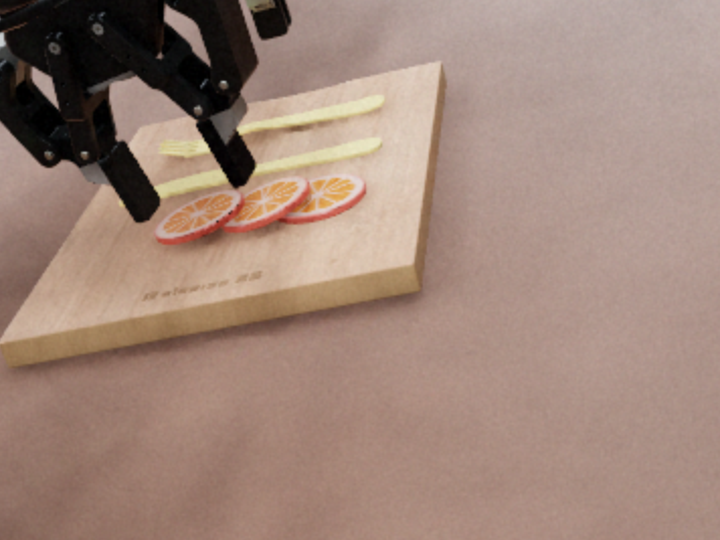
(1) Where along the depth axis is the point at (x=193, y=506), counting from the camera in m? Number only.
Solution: 0.588
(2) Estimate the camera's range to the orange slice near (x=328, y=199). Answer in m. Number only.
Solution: 0.798
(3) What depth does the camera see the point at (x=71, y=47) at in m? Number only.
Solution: 0.624
